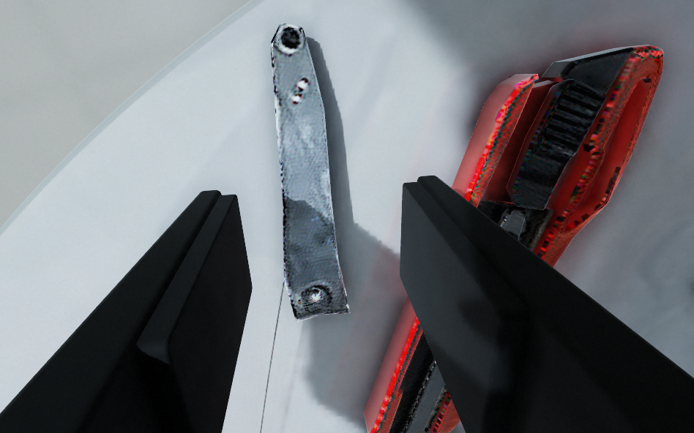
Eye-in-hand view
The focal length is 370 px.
**Question:** Estimate the camera's range to the large red utility knife at (571, 156). (Unit: inches) Leave out the unit.
**Answer:** 3.8

**Question:** quick q: the spot at pixel (240, 191) under 10 inches from the cam? Reply YES or NO.
**Answer:** YES

**Question:** Checking: how far is the spot at pixel (327, 413) from my camera right now (inches)? Leave out the unit.
**Answer:** 5.4

**Question:** camera to the silver nail clipper at (312, 230) distance pls
(Unit: inches) Leave out the unit.
**Answer:** 3.9

